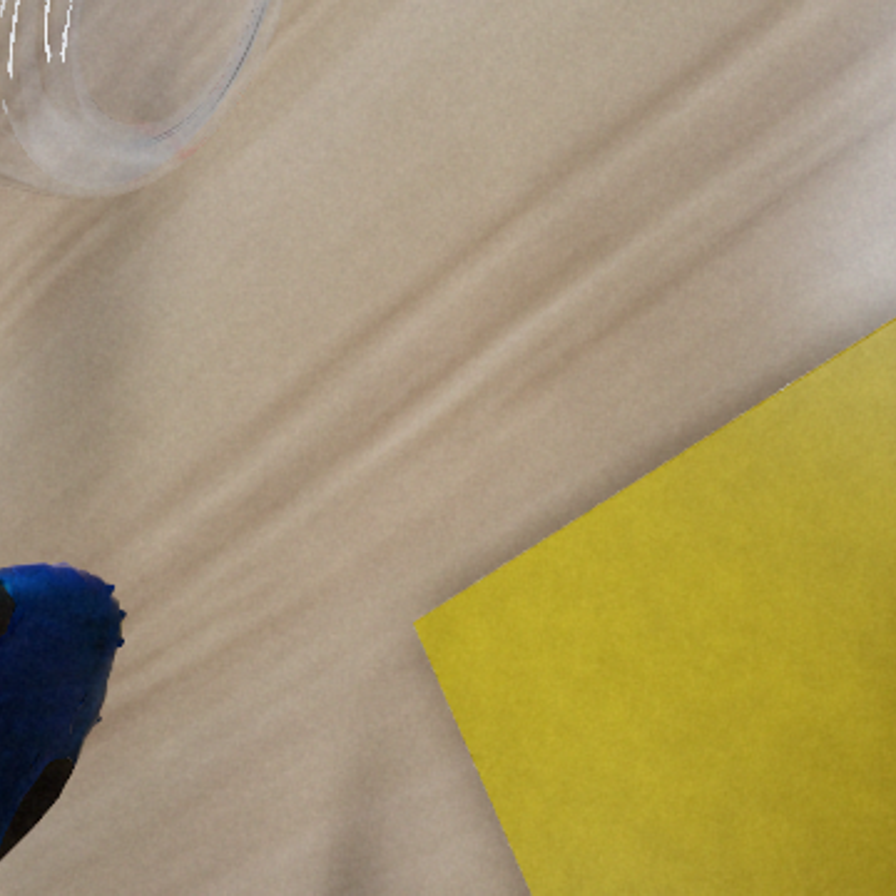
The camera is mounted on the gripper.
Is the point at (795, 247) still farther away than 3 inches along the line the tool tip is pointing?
no
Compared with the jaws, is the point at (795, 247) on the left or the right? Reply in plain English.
To grasp the point at (795, 247), the jaws have to slide right.
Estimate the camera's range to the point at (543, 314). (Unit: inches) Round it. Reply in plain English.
The picture puts the point at (543, 314) at a depth of 5 inches.
